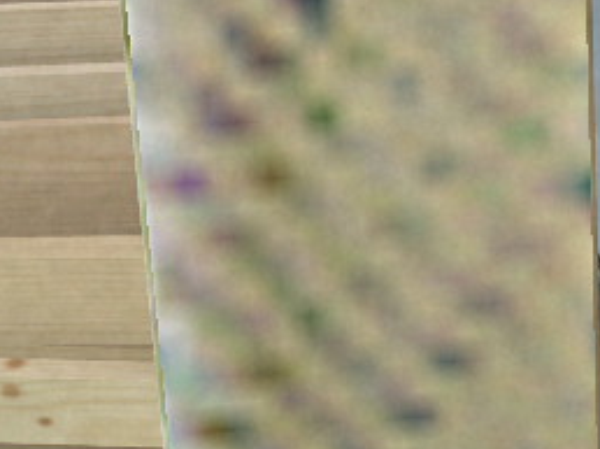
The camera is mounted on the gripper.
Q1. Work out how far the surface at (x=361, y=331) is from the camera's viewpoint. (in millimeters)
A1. 112

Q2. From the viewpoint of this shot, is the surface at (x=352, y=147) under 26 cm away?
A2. Yep.

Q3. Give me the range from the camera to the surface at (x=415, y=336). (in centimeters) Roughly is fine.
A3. 11

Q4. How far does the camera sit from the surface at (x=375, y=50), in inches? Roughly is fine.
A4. 4

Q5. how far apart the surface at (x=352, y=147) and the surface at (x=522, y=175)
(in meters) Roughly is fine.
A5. 0.01

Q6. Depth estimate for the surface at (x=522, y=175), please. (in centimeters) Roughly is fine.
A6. 11

